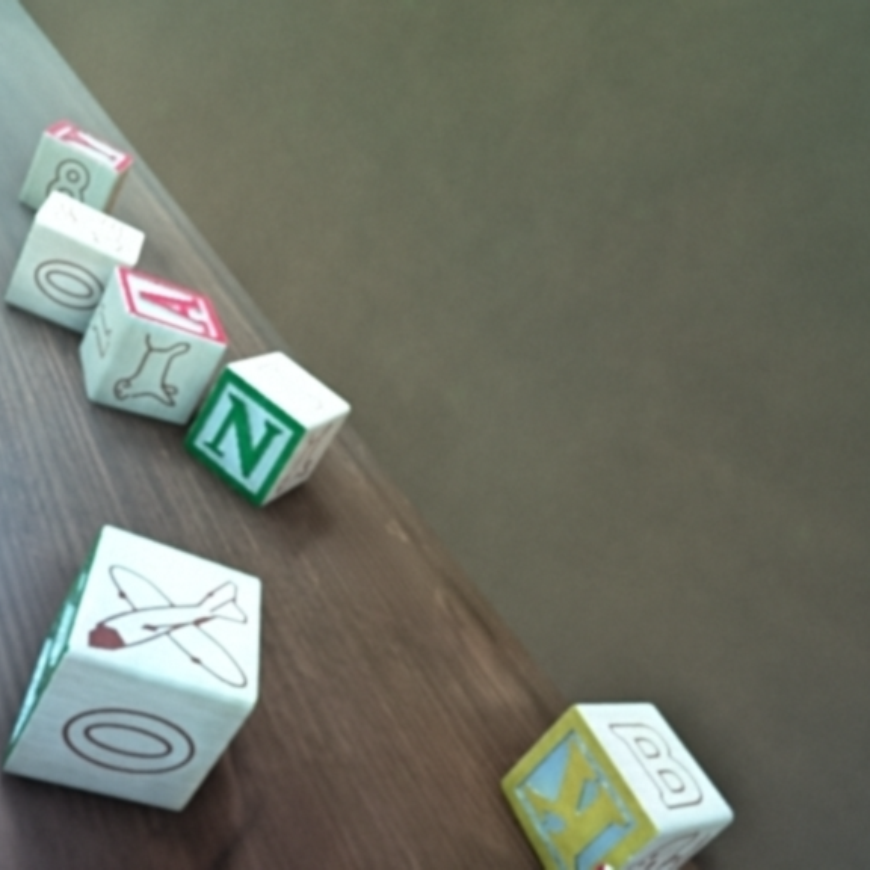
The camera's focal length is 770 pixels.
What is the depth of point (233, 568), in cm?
19.1
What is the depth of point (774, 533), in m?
0.19
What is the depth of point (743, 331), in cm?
20.0
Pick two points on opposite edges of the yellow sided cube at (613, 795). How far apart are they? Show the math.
True span: about 4.1 cm
Endpoints: (536, 853), (681, 744)
Apparent span = sqrt((681 - 536)^2 + (853 - 744)^2) = 181 px
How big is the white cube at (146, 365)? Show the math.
True span: about 4.1 cm
Endpoints: (130, 410), (175, 287)
Apparent span = sqrt((175 - 130)^2 + (410 - 287)^2) = 131 px
